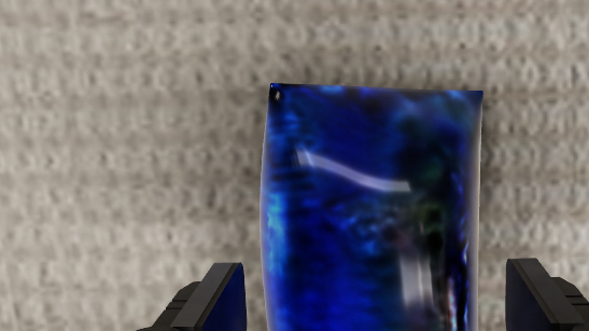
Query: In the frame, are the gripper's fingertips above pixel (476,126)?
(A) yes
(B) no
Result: (B) no
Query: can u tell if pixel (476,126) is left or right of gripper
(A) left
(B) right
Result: (B) right
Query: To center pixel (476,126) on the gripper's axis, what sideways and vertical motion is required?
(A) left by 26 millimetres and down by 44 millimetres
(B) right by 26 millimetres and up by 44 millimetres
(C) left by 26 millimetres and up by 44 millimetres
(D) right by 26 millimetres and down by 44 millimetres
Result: (B) right by 26 millimetres and up by 44 millimetres
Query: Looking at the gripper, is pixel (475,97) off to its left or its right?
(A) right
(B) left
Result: (A) right
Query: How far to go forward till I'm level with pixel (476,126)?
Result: 6 millimetres
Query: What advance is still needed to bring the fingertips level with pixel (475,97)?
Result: 11 millimetres
